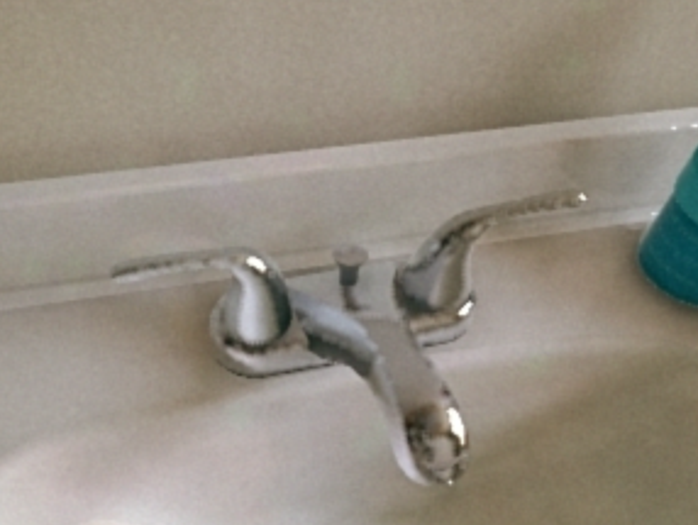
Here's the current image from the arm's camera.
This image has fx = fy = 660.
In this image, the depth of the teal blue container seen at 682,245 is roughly 15.2 inches.
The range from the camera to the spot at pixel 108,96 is 11.9 inches.
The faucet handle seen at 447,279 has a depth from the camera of 13.5 inches.
